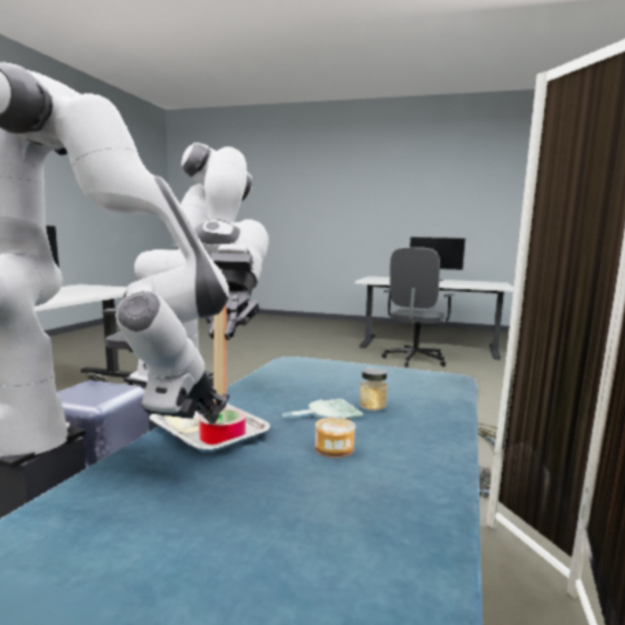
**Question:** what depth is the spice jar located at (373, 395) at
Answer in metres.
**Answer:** Approximately 1.184 m.

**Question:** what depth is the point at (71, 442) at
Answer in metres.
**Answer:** Approximately 0.987 m.

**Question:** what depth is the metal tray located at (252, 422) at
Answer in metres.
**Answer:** Approximately 1.074 m.

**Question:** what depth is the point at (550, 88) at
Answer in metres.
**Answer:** Approximately 1.613 m.

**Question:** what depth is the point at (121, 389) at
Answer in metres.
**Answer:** Approximately 1.232 m.

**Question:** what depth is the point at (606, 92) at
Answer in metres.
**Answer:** Approximately 1.411 m.

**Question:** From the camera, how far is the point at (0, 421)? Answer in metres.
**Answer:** Looks like 0.892 m.

